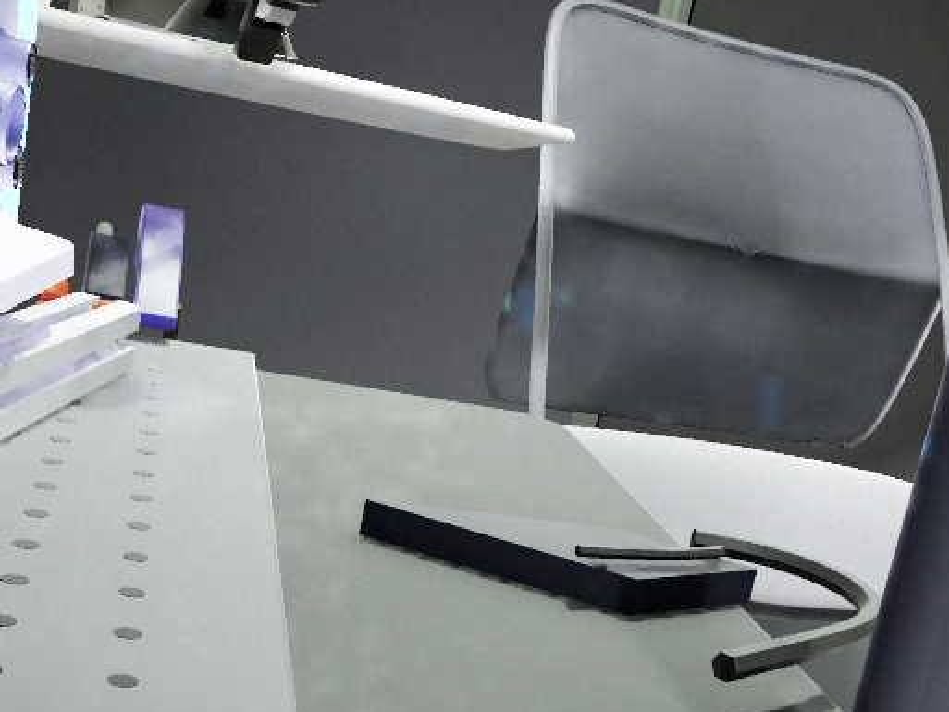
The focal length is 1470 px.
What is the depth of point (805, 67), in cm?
160.9
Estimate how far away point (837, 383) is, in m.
1.655
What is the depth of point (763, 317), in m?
1.566
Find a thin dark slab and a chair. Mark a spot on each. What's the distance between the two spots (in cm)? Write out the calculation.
Thin dark slab: pixel (511, 557), depth ≈ 45.7 cm
Chair: pixel (742, 211), depth ≈ 151.1 cm
Offset across the image ≈ 31.8 cm
Depth offset = 151.1 - 45.7 = 105.4 cm
Distance = sqrt(offset across the image^2 + depth offset^2) = sqrt(31.8^2 + 105.4^2) = 110.1 cm
